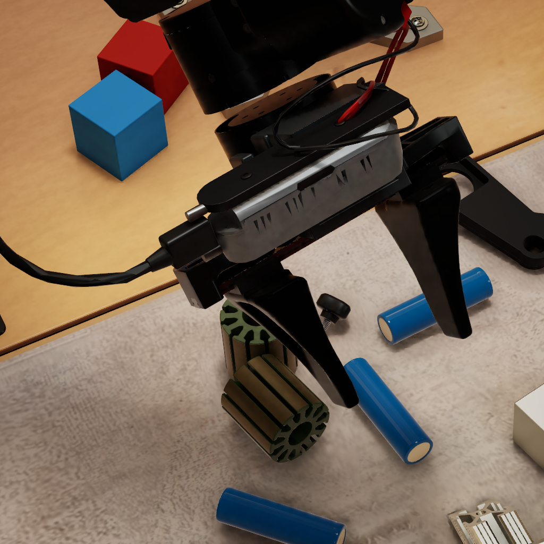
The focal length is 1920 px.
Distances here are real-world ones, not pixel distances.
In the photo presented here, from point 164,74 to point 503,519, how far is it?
374 millimetres

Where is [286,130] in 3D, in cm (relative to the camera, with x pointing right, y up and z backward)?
(0.6, 5.8, -78.6)

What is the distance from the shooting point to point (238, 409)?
1004 millimetres

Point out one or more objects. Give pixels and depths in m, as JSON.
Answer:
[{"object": "small black knob", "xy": [329, 302], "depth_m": 1.059}, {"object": "ribbed cylinder", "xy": [289, 402], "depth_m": 0.990}]

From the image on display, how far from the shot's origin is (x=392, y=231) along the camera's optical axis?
885mm

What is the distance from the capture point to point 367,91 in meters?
0.776

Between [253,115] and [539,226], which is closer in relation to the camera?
[253,115]

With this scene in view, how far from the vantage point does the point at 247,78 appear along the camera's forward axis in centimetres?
81.4

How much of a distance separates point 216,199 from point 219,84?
3.31 inches

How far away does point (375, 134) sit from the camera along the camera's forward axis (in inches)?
29.73

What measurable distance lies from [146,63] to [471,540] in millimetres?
373

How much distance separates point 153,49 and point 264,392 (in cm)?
27.4

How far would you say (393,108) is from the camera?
770 millimetres

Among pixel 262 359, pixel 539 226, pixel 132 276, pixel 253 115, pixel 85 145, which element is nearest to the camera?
pixel 132 276

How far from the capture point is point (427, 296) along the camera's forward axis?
886 mm

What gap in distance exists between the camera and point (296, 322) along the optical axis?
83.3 cm

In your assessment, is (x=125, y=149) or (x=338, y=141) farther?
(x=125, y=149)

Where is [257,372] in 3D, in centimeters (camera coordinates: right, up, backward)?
(-0.7, -5.3, -100.3)
